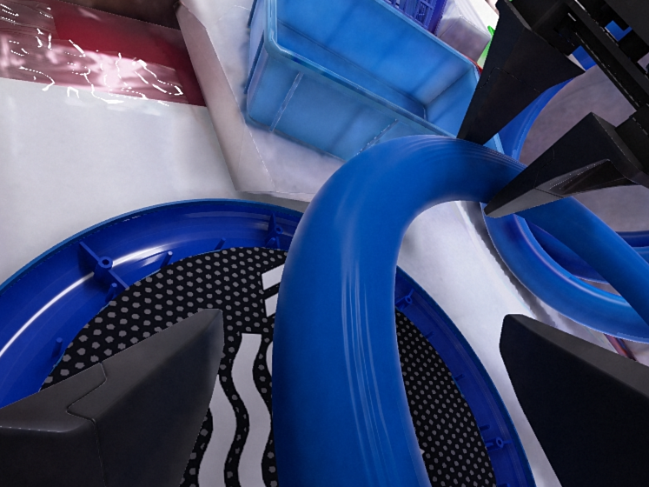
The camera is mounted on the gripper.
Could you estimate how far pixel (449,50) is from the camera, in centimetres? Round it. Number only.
38
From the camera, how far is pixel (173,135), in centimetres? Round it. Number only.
29
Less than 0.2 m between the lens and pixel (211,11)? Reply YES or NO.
NO.
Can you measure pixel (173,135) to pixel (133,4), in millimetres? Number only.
128
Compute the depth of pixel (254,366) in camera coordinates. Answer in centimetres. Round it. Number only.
21
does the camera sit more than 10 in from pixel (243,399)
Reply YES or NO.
NO.
